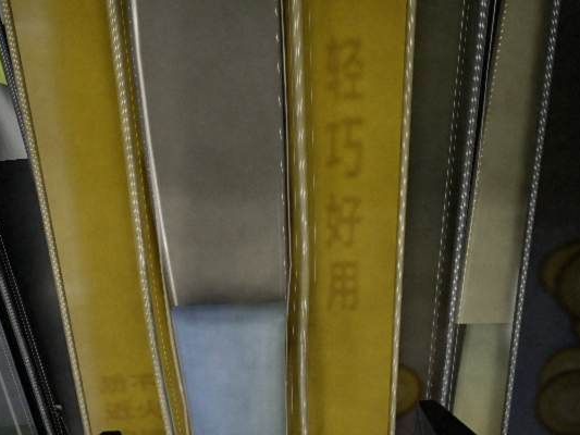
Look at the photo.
**Question:** What's the z-distance of point (x=570, y=216) from the camera? No need to be exact.
**Answer:** 5 inches.

**Question:** How far back from the lens is point (x=34, y=119)? No need to be exact.
**Answer:** 5 inches.

**Question:** What's the distance to point (x=340, y=41) from the camera position? No need to be exact.
**Answer:** 5 inches.

**Question:** From this vantage point, how far off is point (x=474, y=98)? No need to be exact.
**Answer:** 5 inches.

**Question:** For this image, determine the depth of point (x=471, y=81). No need to be exact.
**Answer:** 5 inches.

**Question:** Tell me how far into the scene point (x=526, y=323) sits, measured from the camera. No need to be exact.
**Answer:** 5 inches.

